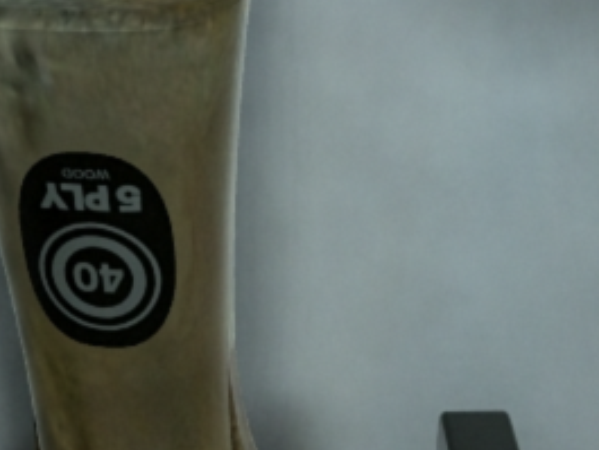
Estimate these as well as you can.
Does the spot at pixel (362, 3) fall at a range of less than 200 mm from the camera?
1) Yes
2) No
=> 1
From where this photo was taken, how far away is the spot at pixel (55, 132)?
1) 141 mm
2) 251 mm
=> 1
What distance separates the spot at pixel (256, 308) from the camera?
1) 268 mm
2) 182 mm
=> 2
